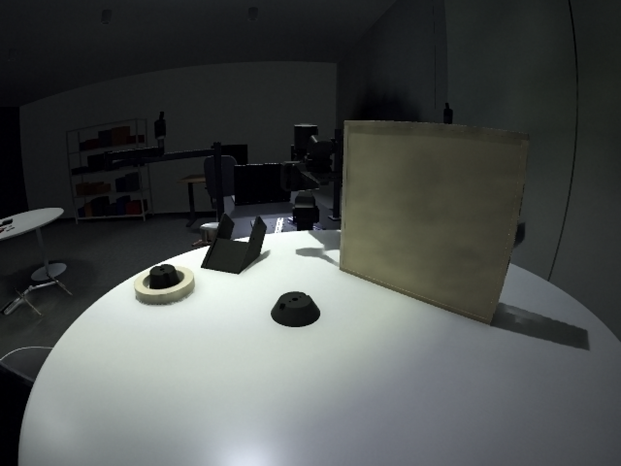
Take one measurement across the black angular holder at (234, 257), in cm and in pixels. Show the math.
Physical size ~ 10.5 cm
Edges: (213, 237), (260, 249)
Apparent size = sqrt((260 - 213)**2 + (249 - 237)**2) = 49 px
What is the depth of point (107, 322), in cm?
36.8
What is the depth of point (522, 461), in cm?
16.6
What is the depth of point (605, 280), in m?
0.55
